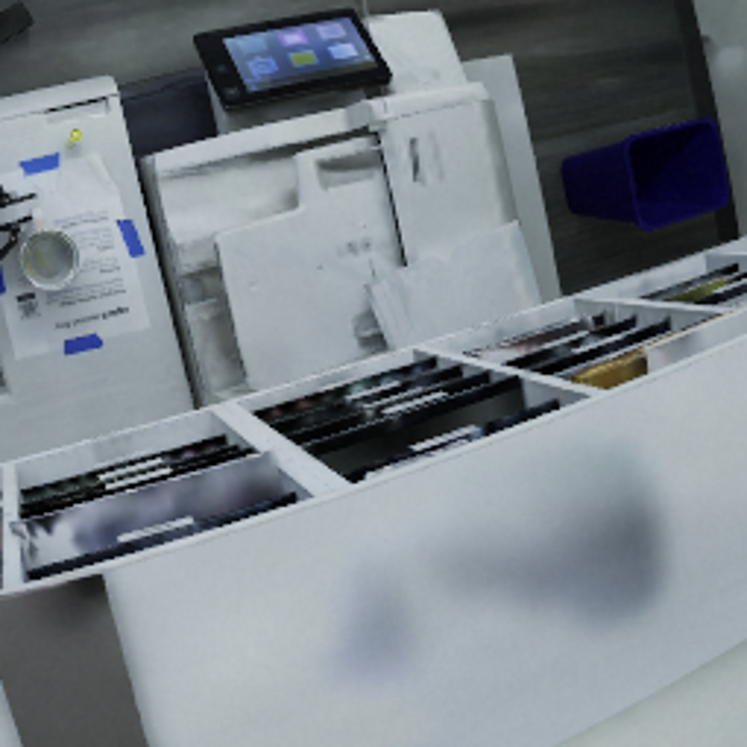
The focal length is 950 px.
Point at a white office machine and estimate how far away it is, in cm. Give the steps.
Position in the image: (394, 183)
Edge pixels: (176, 280), (514, 196)
Size in pixels = √((514 − 176)² + (280 − 196)²) = 348 px
True size ≈ 54.7 cm
Depth = focal length × true size ÷ size in pixels = 950 × 54.7 ÷ 348 = 149.3 cm
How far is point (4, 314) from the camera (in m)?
1.395
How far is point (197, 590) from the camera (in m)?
0.664
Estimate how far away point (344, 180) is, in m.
1.434
